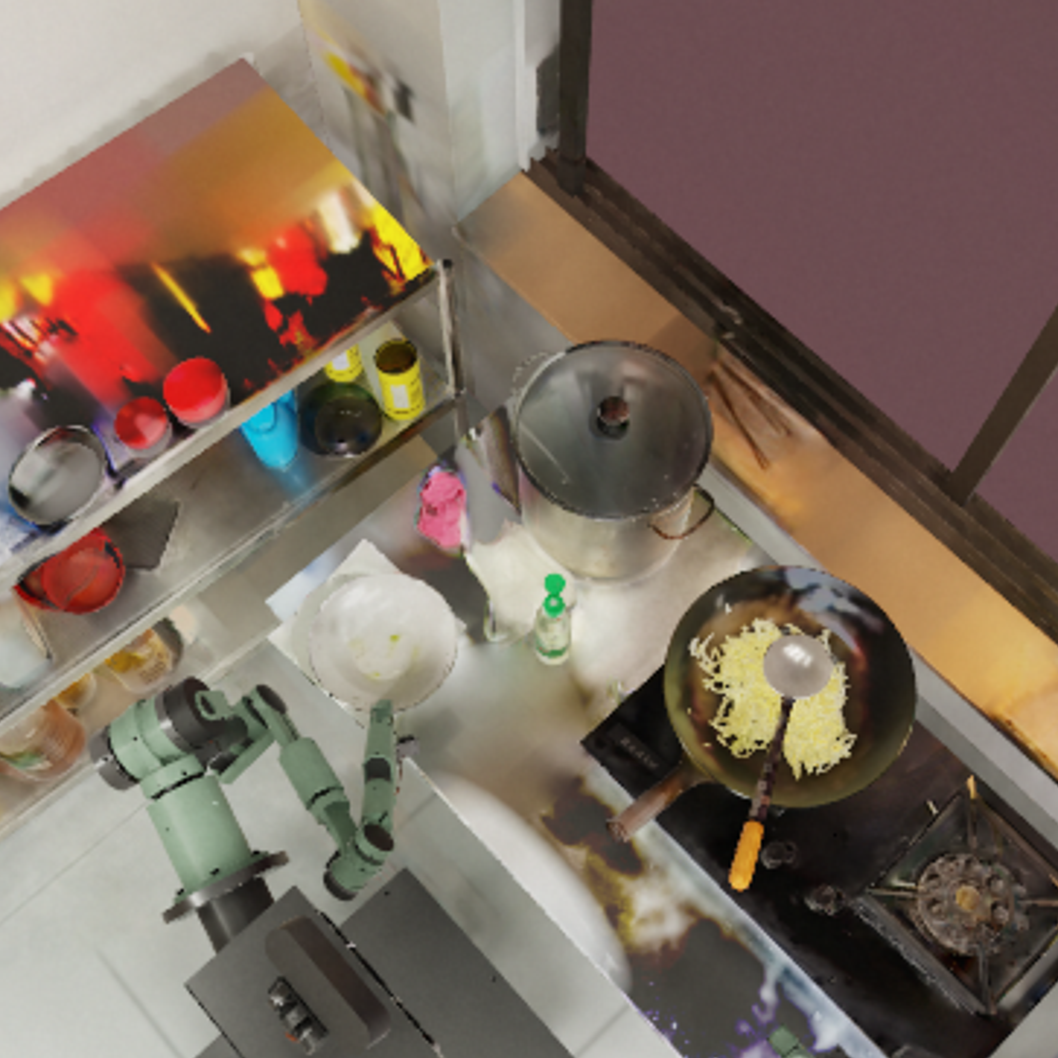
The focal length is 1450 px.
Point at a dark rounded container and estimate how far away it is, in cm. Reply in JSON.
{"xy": [339, 426], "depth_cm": 282.6}
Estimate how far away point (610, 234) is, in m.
2.77
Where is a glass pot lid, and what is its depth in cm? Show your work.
Pixel: (569, 435)
Edges: (510, 431), (714, 431)
Size in the image = 714 - 510 = 204 px
True size ≈ 31.6 cm
Distance = focal length * true size / size in the image = 1450 * 31.6 / 204 = 224.6 cm
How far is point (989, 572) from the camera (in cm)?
249.9
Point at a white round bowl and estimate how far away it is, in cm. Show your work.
Pixel: (389, 625)
Edges: (308, 644), (457, 644)
Size in the image = 457 - 308 = 149 px
True size ≈ 24.3 cm
Distance = focal length * true size / size in the image = 1450 * 24.3 / 149 = 236.5 cm
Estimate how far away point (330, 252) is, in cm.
245.9
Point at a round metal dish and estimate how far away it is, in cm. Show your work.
Pixel: (48, 476)
Edges: (17, 515), (95, 437)
Size in the image = sqrt((95 - 17)^2 + (515 - 437)^2) = 110 px
True size ≈ 17.2 cm
Distance = focal length * true size / size in the image = 1450 * 17.2 / 110 = 226.7 cm
